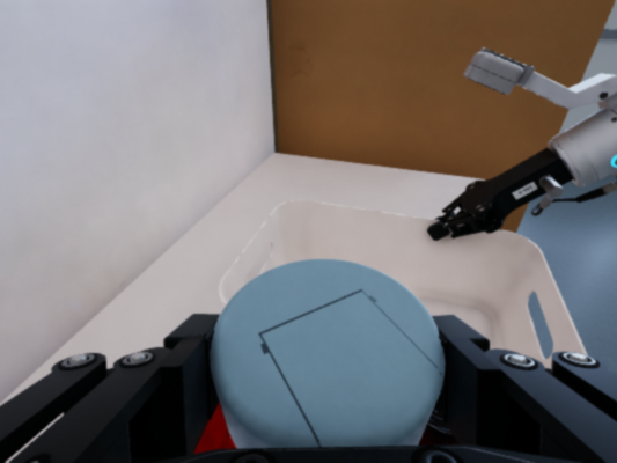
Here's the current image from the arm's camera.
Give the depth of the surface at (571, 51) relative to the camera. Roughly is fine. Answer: Approx. 61 cm
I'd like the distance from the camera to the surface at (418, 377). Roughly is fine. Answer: Approx. 6 cm
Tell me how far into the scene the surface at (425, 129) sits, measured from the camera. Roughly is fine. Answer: Approx. 76 cm
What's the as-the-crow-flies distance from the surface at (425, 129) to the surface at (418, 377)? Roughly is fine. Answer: Approx. 78 cm
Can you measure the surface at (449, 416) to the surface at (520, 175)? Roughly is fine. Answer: Approx. 34 cm
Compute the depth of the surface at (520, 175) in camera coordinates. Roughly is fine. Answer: Approx. 34 cm
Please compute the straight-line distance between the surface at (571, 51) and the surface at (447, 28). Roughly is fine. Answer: Approx. 22 cm
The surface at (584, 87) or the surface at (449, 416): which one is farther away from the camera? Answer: The surface at (584, 87)
